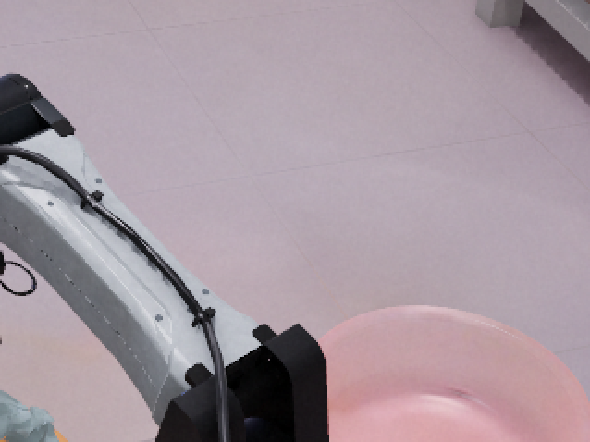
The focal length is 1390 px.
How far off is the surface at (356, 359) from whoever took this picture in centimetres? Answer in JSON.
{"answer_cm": 139}
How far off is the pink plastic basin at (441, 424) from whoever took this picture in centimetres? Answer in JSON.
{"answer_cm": 139}
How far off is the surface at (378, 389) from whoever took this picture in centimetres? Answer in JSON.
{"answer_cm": 142}
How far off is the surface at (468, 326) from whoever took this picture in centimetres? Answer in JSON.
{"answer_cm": 141}
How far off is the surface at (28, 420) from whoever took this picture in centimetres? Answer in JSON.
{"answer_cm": 107}
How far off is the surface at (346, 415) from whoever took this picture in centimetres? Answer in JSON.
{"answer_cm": 139}
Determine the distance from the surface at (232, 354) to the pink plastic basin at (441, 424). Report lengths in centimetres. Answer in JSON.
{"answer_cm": 71}
